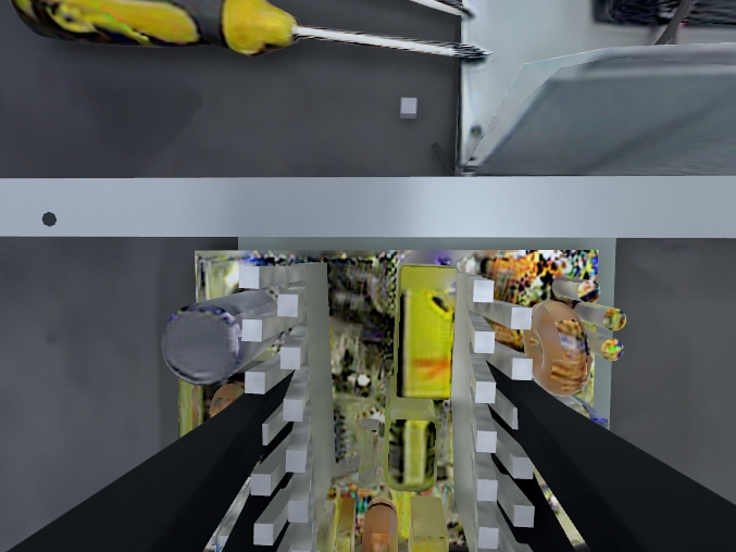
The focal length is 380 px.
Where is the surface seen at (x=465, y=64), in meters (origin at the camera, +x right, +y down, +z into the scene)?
(0.034, -0.072, 0.133)

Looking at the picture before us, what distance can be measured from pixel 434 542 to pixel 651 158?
0.130 meters

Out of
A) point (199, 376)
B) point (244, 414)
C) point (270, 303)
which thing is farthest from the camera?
point (270, 303)

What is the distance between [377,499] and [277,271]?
9.1 centimetres

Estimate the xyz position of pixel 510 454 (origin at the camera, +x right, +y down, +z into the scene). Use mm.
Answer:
(29, 36, 77)

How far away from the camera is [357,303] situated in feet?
0.436

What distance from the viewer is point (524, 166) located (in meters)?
0.120

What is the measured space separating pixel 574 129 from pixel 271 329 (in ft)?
0.266

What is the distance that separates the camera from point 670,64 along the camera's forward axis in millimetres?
59

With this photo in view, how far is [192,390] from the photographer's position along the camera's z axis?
0.391ft

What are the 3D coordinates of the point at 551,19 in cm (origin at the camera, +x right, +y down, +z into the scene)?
(6.2, -8.7, 13.0)

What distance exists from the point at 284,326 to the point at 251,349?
25 mm

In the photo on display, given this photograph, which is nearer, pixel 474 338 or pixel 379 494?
pixel 474 338

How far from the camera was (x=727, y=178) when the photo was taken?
0.170 ft

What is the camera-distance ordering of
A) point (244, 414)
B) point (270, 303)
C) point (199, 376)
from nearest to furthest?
1. point (244, 414)
2. point (199, 376)
3. point (270, 303)

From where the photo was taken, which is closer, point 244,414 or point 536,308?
point 244,414

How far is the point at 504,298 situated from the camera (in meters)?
0.130

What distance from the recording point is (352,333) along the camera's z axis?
134 millimetres

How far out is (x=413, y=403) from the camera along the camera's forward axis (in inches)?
4.11

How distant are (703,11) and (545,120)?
0.093m

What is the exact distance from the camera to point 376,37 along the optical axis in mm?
131

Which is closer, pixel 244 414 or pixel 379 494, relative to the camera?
pixel 244 414

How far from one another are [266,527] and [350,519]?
0.058 m
